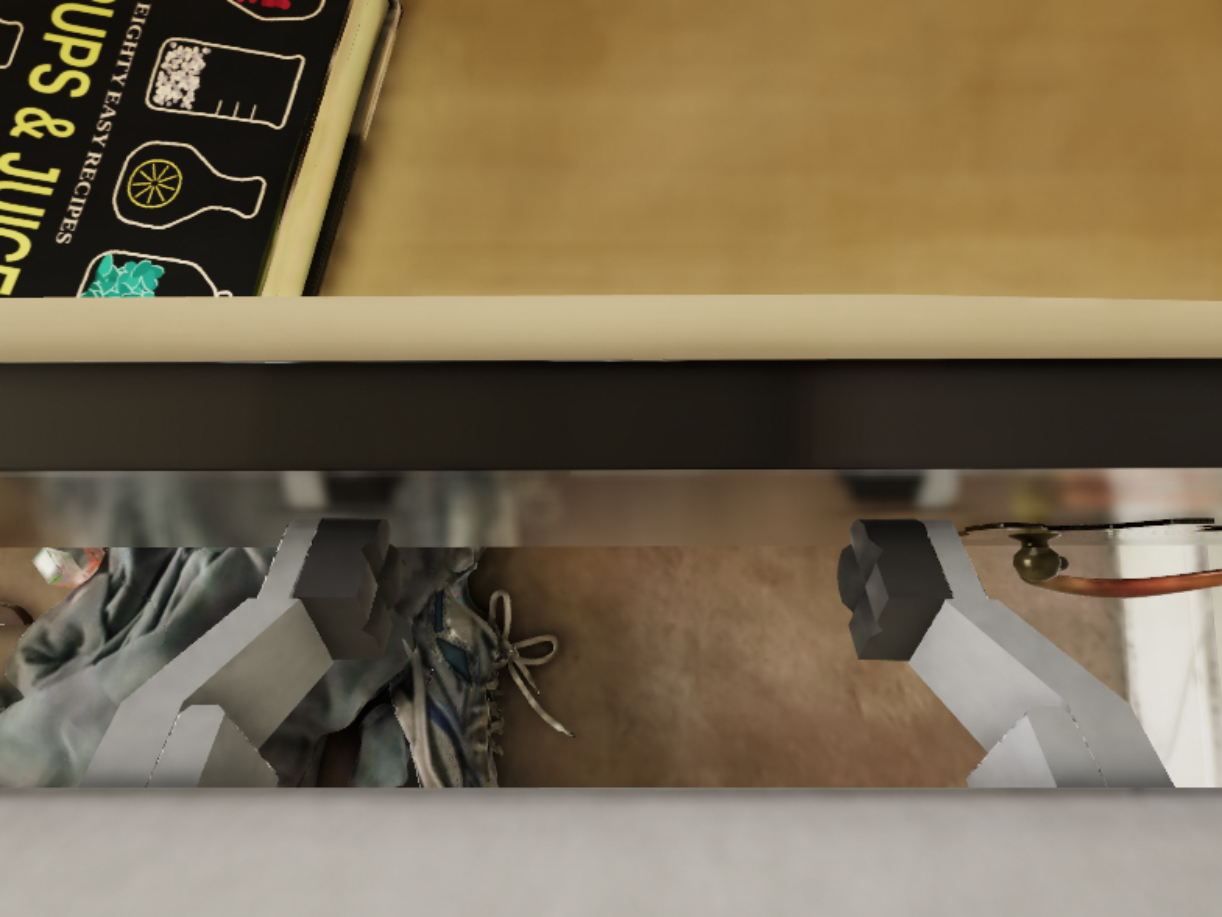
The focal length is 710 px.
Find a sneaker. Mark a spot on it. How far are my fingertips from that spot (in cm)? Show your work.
Where the fingertips would meet: at (620, 536), depth ≈ 12.2 cm
Sneaker: at (452, 638), depth ≈ 61.4 cm
Ahead = object depth - fingertip depth = 61.4 - 12.2 = 49.2 cm
Right of the fingertips ≈ -13.5 cm
Down from the fingertips ≈ 13.4 cm
Total distance = √(ahead² + right² + down²) = √(49.2² + (-13.5)² + 13.4²) = 52.7 cm
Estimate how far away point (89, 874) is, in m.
0.069
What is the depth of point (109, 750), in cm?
8.6
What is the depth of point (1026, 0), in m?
0.238
